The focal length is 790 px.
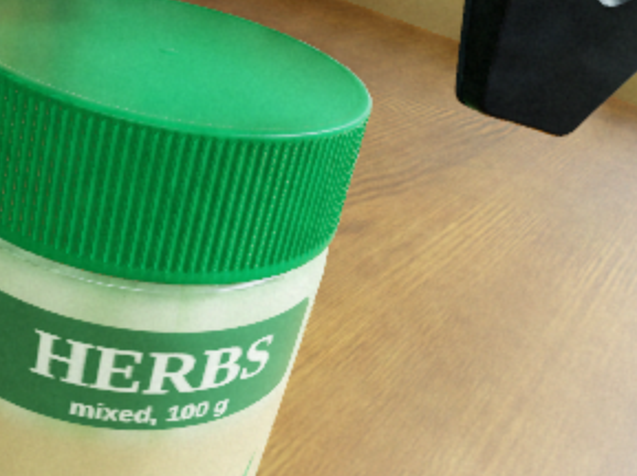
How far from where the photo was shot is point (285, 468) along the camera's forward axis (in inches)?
6.75

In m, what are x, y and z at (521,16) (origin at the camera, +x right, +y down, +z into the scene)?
(0.020, -0.022, 0.077)

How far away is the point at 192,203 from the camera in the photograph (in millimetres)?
100

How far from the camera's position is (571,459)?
0.202 metres

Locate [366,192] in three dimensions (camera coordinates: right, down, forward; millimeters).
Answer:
(19, -18, 312)

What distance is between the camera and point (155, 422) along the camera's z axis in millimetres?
117

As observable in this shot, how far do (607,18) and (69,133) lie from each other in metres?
0.062

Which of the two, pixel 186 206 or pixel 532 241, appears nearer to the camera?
pixel 186 206

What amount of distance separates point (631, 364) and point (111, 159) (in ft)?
0.661

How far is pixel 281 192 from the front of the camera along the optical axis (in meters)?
0.106

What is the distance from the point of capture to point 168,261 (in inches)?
4.07

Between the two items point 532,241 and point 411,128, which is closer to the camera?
point 532,241

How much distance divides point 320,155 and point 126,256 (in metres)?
0.030

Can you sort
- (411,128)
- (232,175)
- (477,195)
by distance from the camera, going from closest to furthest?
(232,175) → (477,195) → (411,128)

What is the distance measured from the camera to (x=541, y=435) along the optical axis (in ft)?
0.678

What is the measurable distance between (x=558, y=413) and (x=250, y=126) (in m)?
0.149

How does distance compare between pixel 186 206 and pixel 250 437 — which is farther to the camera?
pixel 250 437

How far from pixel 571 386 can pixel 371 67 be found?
297mm

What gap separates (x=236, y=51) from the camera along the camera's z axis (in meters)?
0.132

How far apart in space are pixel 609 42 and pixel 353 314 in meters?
0.155

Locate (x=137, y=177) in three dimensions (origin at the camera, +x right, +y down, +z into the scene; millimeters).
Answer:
(-23, -8, 97)

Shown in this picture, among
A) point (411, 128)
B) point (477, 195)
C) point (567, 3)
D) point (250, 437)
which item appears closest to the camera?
point (567, 3)

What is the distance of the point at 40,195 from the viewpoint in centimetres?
9.9
